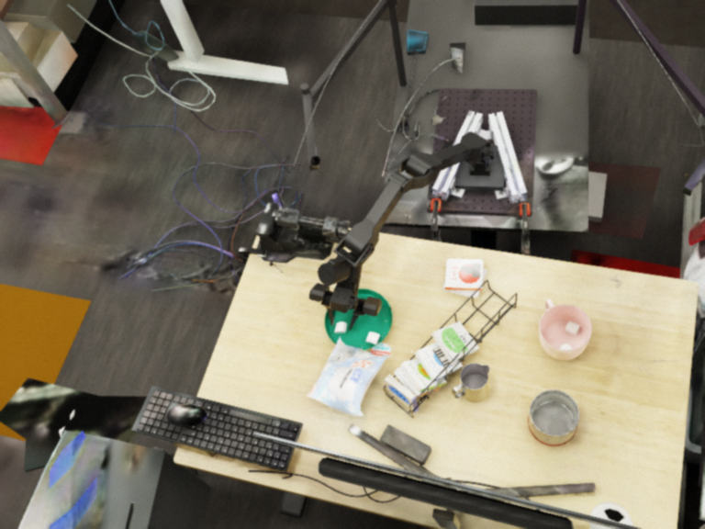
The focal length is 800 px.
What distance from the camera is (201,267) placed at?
322.4cm

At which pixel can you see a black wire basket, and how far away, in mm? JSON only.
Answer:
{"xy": [481, 331], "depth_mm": 1974}

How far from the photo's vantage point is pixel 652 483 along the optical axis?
1.844 meters

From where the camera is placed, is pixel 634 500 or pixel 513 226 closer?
pixel 634 500

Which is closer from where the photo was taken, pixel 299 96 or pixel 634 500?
pixel 634 500

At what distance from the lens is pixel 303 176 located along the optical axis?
3363mm

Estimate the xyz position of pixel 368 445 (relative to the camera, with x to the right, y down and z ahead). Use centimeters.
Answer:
(4.0, 45.2, 199.2)

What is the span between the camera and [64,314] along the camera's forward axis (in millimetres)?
3216

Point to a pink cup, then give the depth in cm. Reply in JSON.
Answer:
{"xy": [555, 334], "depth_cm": 204.6}

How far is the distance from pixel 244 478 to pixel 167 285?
1373 millimetres

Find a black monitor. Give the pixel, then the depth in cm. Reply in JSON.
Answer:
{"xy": [352, 474], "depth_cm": 156.5}

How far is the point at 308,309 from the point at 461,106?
825 millimetres

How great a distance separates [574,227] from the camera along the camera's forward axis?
2.257 meters

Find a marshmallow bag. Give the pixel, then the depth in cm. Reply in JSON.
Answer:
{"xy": [340, 380], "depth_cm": 198.7}

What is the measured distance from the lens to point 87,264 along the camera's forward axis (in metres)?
3.318

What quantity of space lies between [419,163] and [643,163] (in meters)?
1.473

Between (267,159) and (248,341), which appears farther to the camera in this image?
(267,159)

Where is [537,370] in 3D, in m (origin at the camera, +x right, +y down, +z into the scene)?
(0.467, 0.268, 2.017)

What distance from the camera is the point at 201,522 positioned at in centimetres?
272.7

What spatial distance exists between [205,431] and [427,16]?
1.580 metres

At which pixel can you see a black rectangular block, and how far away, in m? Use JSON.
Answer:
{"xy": [397, 443], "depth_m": 1.952}

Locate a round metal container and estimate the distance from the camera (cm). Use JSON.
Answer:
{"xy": [555, 413], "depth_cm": 193.0}

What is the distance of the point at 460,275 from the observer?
2.151 metres
